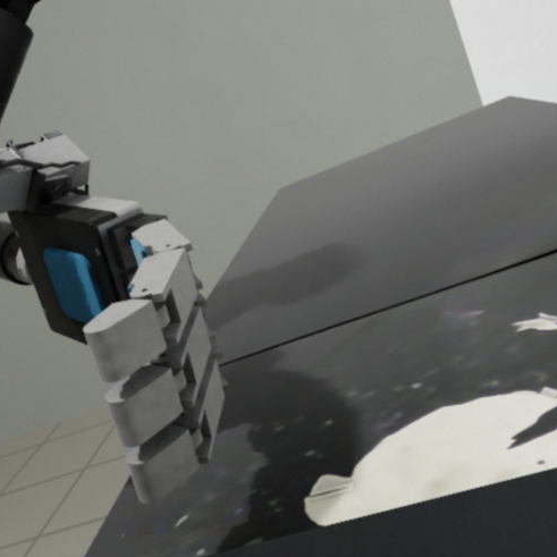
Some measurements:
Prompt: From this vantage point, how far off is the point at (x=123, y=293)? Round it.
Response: 43 centimetres

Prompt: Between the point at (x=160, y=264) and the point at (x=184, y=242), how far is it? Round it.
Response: 3 centimetres

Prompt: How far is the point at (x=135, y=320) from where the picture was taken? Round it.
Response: 28 centimetres

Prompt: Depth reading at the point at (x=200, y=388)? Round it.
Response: 35 centimetres

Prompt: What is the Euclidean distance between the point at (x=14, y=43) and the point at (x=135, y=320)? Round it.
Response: 39 centimetres

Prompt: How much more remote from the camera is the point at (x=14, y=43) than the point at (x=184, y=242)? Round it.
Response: 22 centimetres

